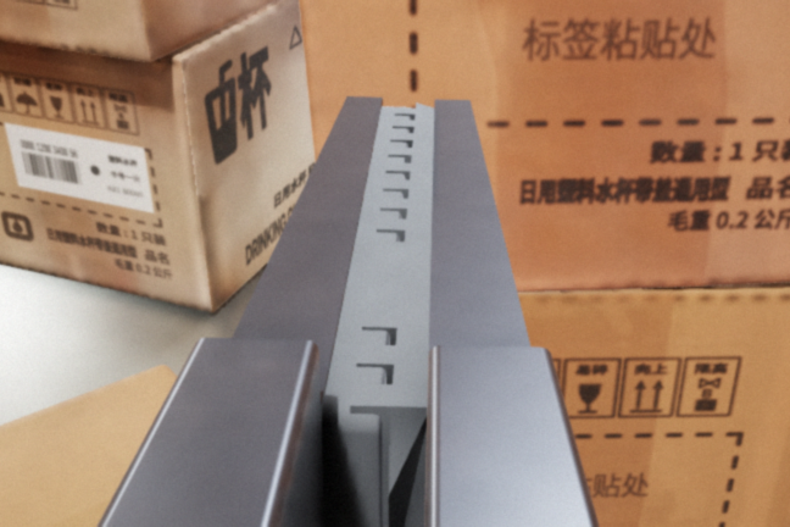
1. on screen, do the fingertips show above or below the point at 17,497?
Above.
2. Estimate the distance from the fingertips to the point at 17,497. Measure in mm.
Approximately 108 millimetres.
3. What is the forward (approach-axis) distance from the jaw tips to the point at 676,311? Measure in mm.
Approximately 109 millimetres.
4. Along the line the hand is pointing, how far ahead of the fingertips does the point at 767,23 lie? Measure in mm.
Approximately 103 millimetres.
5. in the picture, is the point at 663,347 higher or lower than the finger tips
Lower.
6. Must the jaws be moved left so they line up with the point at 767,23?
Nope.
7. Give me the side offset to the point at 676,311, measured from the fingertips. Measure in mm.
59 millimetres right.
